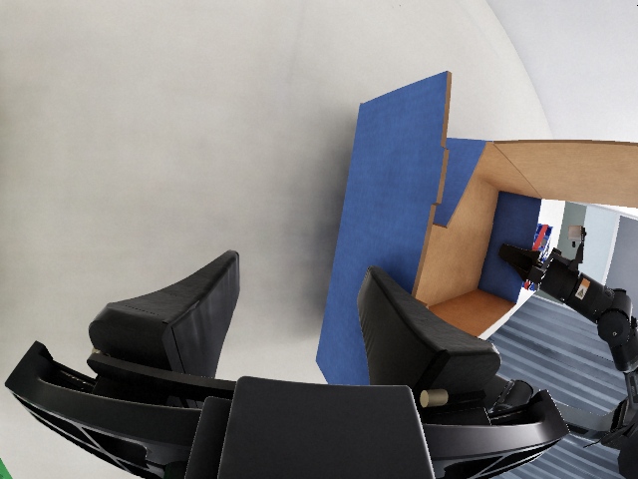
**hey which is further back, the spot at pixel (536, 27) or the spot at pixel (279, 55)
Answer in a sentence.**
The spot at pixel (536, 27) is deeper.

**What's the z-distance of the spot at pixel (455, 311) from the camera? Answer in a sentence.**
It's 0.324 metres away.

**Please report the distance between the lens and the spot at pixel (546, 78). Answer in a sentence.**
I'd say 0.444 metres.

**Given the spot at pixel (244, 243) and the spot at pixel (120, 220), return the one farther from the camera. Tell me briefly.**
The spot at pixel (244, 243), by depth.

**The spot at pixel (285, 172) is how far from the camera? Tell me briefly.**
Roughly 0.174 metres from the viewpoint.

